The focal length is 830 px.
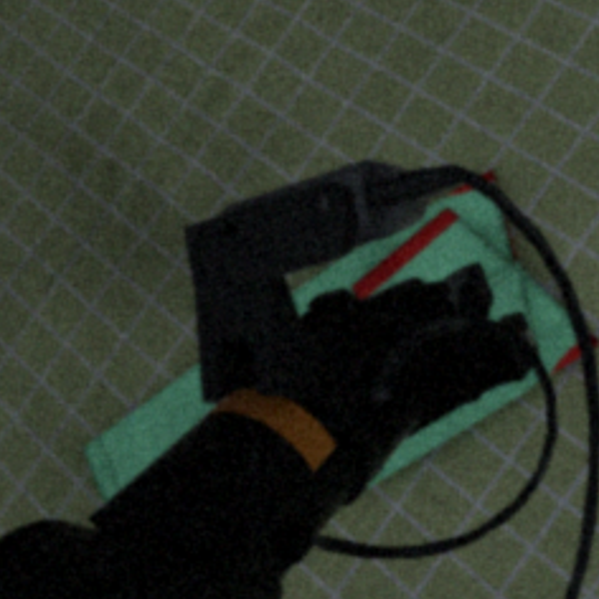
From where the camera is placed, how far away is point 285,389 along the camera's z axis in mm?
285

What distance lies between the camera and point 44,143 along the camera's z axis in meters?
0.835

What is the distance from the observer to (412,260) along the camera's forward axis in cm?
62.0

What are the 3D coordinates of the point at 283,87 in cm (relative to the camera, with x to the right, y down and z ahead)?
(-1.2, -18.4, 72.6)

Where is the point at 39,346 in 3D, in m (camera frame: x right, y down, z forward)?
(-0.225, 0.041, 0.782)

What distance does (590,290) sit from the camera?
568 millimetres

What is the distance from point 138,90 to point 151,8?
0.083 m

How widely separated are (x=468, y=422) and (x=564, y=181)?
0.192 metres

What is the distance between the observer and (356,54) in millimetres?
699

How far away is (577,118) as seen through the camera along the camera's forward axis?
1.964ft

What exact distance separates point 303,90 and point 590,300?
309mm

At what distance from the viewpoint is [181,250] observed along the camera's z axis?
73.6cm

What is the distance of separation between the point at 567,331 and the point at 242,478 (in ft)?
1.196

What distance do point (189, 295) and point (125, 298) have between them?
0.209 feet

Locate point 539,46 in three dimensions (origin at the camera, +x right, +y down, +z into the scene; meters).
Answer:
(0.188, -0.198, 0.625)

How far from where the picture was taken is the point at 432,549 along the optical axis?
262 millimetres

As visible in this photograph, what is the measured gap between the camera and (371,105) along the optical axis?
2.238 ft
